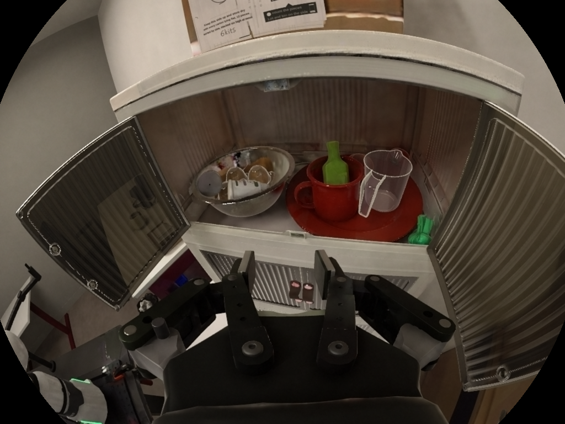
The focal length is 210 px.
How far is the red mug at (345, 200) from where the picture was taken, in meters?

Approximately 0.306 m.

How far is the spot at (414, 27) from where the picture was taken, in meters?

Approximately 0.244 m.

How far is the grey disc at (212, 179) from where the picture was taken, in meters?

Approximately 0.344 m.

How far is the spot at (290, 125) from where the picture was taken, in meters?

Approximately 0.461 m.

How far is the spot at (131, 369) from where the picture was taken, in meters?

Approximately 0.390 m.

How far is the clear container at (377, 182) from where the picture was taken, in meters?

Approximately 0.287 m.

